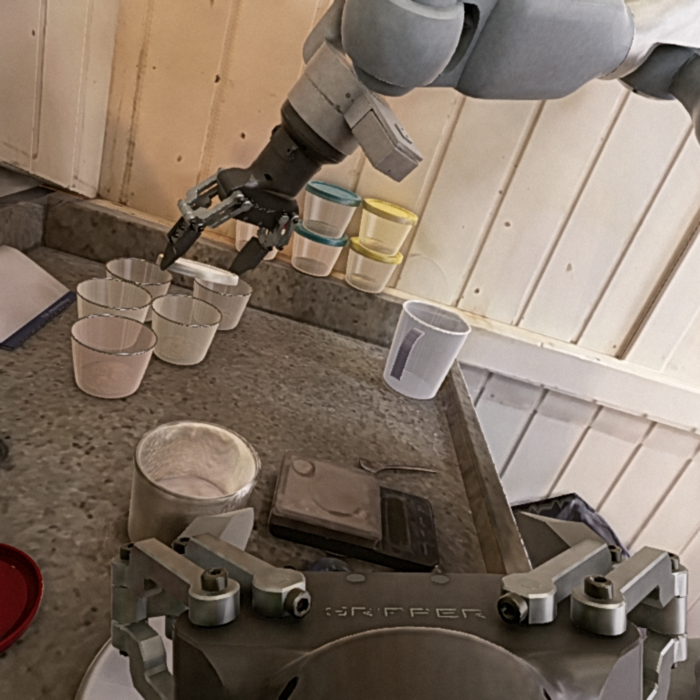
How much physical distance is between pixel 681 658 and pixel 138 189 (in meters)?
0.829

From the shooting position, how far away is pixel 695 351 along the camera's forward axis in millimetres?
891

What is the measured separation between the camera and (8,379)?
0.499 metres

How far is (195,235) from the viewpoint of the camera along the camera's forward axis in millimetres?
502

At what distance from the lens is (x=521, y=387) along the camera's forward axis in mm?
930

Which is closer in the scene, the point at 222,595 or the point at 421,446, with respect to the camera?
the point at 222,595

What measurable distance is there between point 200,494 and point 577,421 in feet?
2.423

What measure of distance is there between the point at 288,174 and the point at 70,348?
0.293 metres

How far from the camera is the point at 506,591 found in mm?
113

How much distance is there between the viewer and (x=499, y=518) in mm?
516

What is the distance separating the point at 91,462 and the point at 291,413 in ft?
0.689

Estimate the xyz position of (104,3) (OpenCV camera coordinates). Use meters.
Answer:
(-0.296, -0.417, 0.666)

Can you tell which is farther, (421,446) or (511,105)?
(511,105)

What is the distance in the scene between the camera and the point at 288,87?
0.741 metres

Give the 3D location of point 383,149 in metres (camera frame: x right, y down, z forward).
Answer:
(0.025, -0.154, 0.423)

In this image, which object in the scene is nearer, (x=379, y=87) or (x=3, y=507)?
(x=3, y=507)

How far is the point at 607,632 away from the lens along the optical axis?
0.105 meters

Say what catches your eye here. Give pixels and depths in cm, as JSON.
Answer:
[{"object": "small scale", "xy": [372, 522], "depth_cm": 43.8}, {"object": "teal-lidded container", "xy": [317, 213], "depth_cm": 74.1}, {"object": "pinkish cup", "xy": [124, 350], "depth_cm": 56.0}, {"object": "translucent measuring jug", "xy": [427, 361], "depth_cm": 67.8}]
